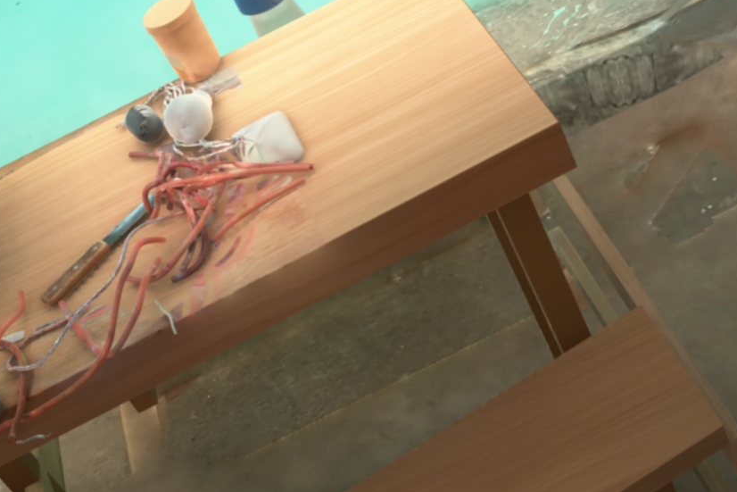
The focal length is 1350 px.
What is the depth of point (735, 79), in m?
2.482
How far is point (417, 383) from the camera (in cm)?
223.7
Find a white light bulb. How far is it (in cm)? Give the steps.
Location: (185, 126)
Opposite edges: (164, 114), (212, 114)
Size in the image = 212 - 164 = 48 px
Actual size ≈ 5.8 cm
Distance = focal length * actual size / size in the image = 1350 * 5.8 / 48 = 163.1 cm
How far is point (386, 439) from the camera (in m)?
2.172
